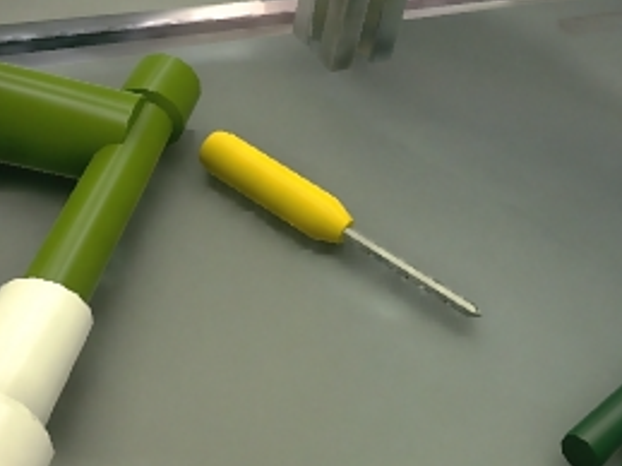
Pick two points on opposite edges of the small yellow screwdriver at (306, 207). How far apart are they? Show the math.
Real size ≈ 9.9 cm
Opposite edges: (204, 143), (482, 316)
Apparent size = √((482 − 204)² + (316 − 143)²) = 327 px
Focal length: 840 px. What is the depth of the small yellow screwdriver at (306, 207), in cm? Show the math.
Distance from the camera = focal length × real size / apparent size = 840 × 9.9 / 327 = 25.4 cm
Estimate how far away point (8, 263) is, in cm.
22.0
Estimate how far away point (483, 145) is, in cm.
31.1
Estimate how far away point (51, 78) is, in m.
0.23
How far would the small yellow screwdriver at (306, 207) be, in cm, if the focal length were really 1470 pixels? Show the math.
Distance from the camera = focal length × real size / apparent size = 1470 × 9.9 / 327 = 44.5 cm
